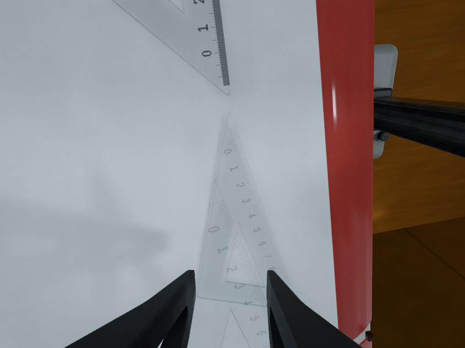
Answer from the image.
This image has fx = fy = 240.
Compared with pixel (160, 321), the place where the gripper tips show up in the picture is higher.
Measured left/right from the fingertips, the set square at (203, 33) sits 1.2 cm left.
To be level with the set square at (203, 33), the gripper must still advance 2.7 cm.
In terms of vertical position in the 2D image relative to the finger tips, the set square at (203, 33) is further up.
